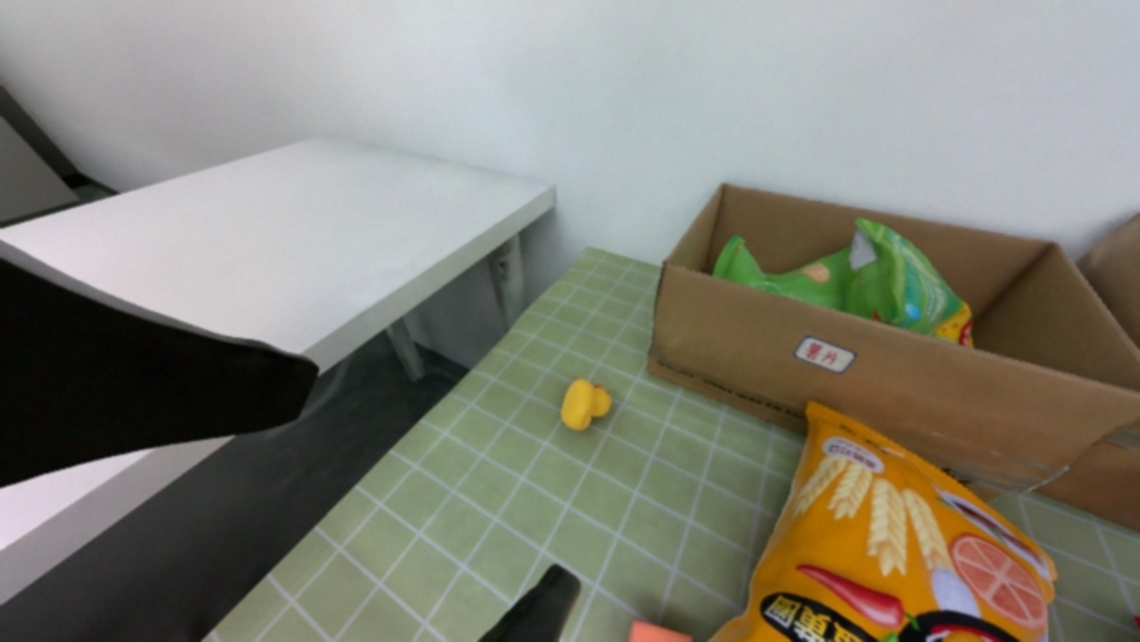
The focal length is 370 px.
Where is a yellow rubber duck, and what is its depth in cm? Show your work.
Position in the image: (595, 404)
Edges: (564, 398), (607, 413)
Apparent size = √((607 − 564)² + (413 − 398)²) = 46 px
Real size ≈ 4.5 cm
Distance = focal length × real size / apparent size = 370 × 4.5 / 46 = 36.2 cm
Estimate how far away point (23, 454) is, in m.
0.079
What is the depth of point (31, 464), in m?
0.081
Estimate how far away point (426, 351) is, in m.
1.254
